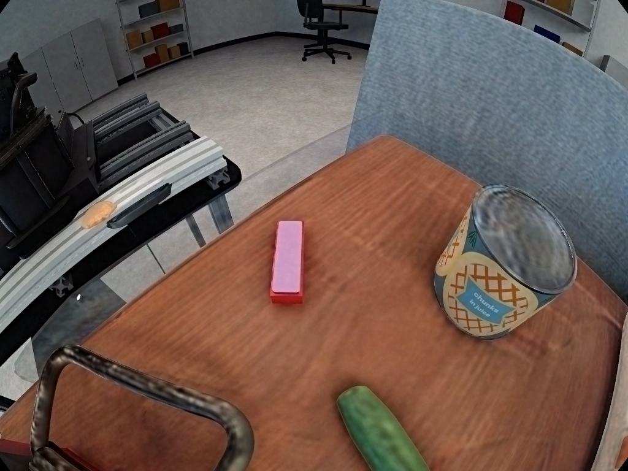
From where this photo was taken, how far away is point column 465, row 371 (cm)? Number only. 10.6
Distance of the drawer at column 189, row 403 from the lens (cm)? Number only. 6.8
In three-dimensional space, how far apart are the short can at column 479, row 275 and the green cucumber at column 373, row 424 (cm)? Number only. 7.4
